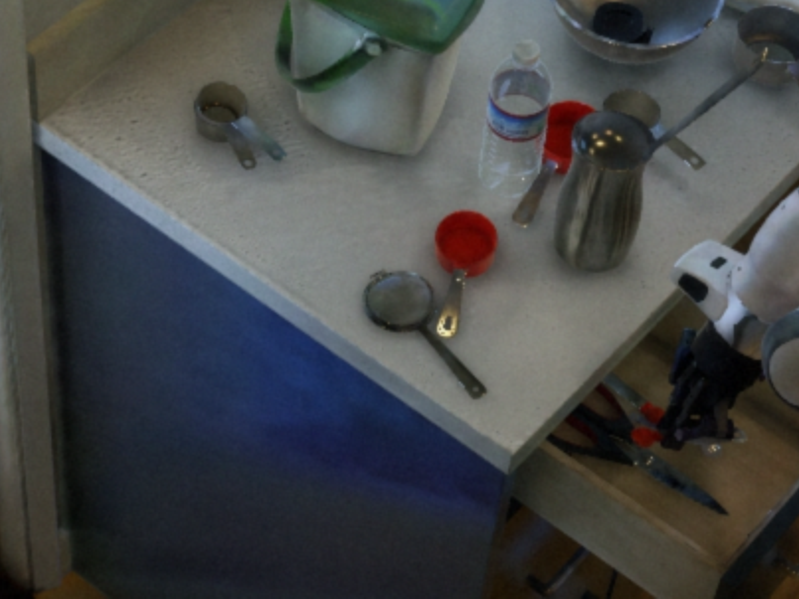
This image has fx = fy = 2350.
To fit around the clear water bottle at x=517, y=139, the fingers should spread 6 centimeters.
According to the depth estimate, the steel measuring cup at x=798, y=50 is 258 centimeters from the camera.
